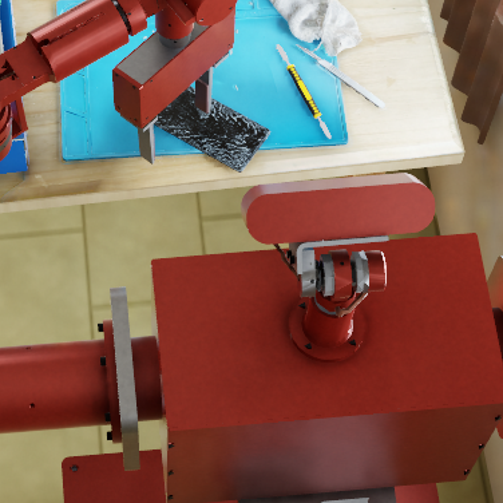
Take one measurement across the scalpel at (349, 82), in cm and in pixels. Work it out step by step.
True span ≈ 13.9 cm
Edge pixels: (296, 44), (383, 106)
Span in the image = √((383 − 296)² + (106 − 44)²) = 107 px
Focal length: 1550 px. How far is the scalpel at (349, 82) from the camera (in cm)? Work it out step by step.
Depth = focal length × true span ÷ span in the image = 1550 × 13.9 ÷ 107 = 201.4 cm
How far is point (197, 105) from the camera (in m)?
1.918
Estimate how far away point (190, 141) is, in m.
1.937
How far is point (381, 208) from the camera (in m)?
1.258
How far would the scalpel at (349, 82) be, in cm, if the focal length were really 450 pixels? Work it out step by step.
Depth = focal length × true span ÷ span in the image = 450 × 13.9 ÷ 107 = 58.5 cm
